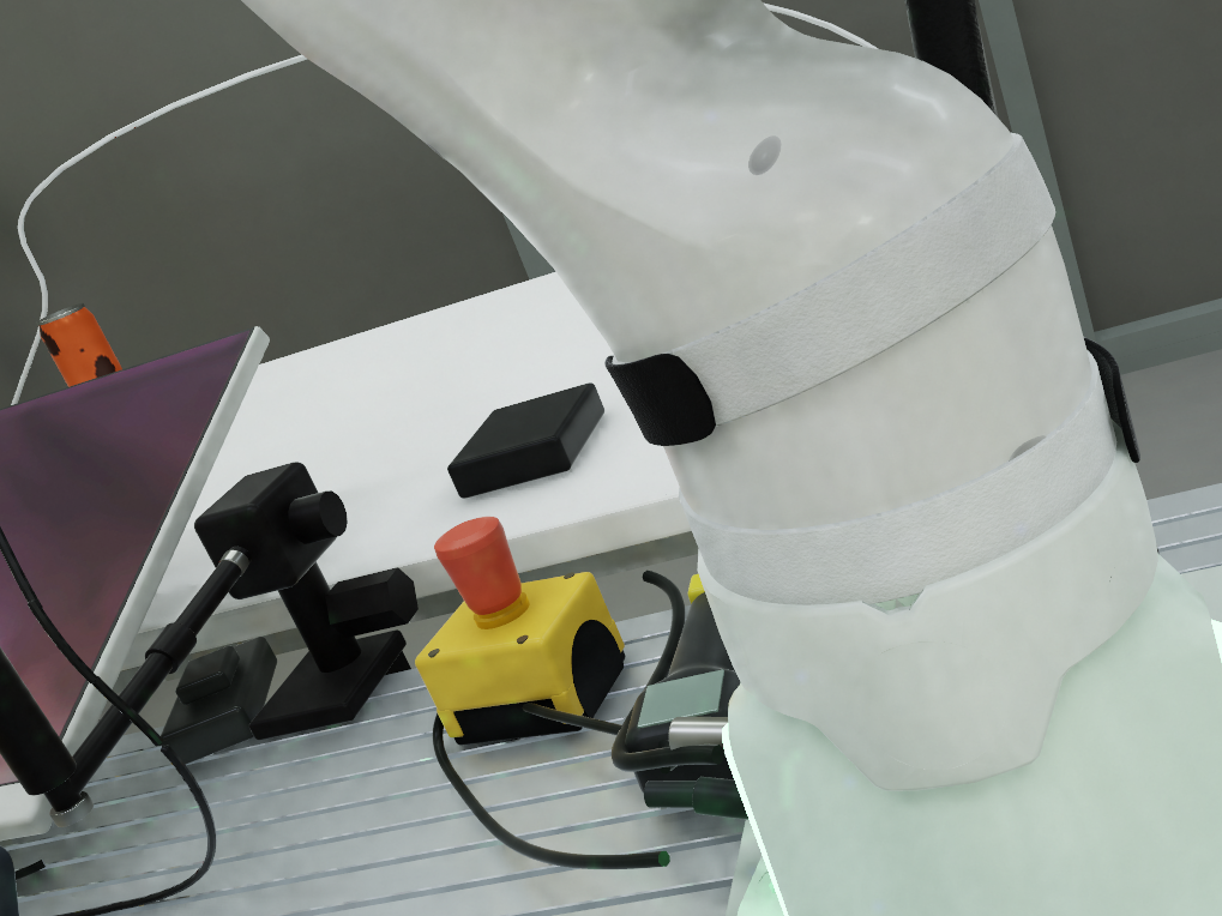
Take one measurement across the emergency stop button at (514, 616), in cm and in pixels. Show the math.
True size ~ 9.8 cm
Endpoints: (505, 533), (529, 737)
Size in the image = sqrt((529 - 505)**2 + (737 - 533)**2) = 205 px
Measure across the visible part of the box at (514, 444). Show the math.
True size ~ 10.6 cm
Endpoints: (449, 463), (599, 420)
Size in the image = sqrt((599 - 449)**2 + (463 - 420)**2) = 156 px
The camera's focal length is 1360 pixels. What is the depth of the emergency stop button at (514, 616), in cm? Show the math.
Depth = focal length * true size / size in the image = 1360 * 9.8 / 205 = 65.0 cm
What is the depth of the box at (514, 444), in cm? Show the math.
Depth = focal length * true size / size in the image = 1360 * 10.6 / 156 = 92.4 cm
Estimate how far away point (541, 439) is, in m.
0.846
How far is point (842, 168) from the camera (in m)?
0.286
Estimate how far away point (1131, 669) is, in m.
0.339
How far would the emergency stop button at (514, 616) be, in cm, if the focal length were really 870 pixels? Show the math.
Depth = focal length * true size / size in the image = 870 * 9.8 / 205 = 41.6 cm
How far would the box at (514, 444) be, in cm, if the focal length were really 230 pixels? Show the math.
Depth = focal length * true size / size in the image = 230 * 10.6 / 156 = 15.6 cm
